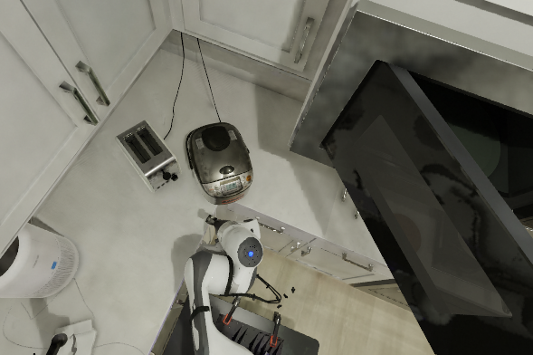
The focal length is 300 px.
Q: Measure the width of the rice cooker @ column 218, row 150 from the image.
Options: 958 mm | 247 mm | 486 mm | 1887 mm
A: 247 mm
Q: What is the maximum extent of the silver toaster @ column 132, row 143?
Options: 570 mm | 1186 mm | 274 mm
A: 274 mm
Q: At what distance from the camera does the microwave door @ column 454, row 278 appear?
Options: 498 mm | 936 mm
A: 498 mm
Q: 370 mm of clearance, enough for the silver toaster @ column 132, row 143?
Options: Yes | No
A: Yes
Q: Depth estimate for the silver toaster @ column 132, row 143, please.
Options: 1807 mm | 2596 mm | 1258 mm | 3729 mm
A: 1258 mm
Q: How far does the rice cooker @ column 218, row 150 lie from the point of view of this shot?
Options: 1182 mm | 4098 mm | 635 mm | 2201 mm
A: 1182 mm
